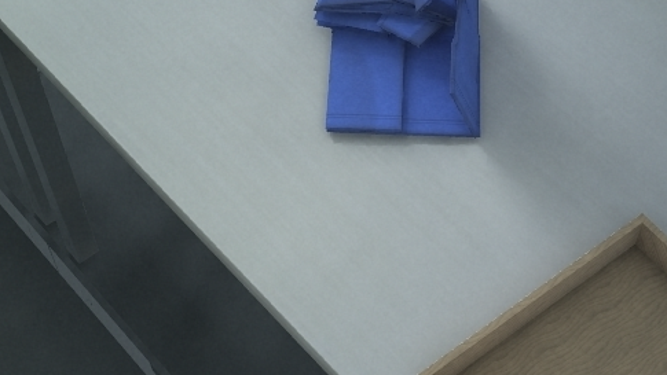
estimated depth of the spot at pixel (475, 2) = 1.38 meters
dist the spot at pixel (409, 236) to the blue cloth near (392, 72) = 0.20 meters
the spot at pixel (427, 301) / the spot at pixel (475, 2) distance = 0.37 meters
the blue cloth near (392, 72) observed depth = 1.34 meters
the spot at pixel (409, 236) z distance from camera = 1.23 meters
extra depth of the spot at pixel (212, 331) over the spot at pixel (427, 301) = 0.83 meters
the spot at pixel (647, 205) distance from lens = 1.24 meters
